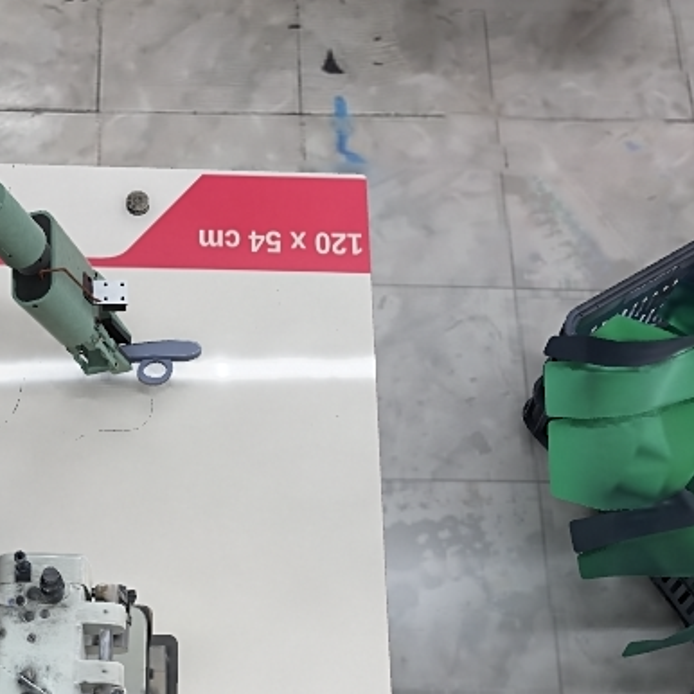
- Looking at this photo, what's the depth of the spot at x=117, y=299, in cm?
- 152 cm
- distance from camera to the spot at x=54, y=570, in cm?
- 126 cm
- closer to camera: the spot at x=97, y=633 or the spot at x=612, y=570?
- the spot at x=97, y=633
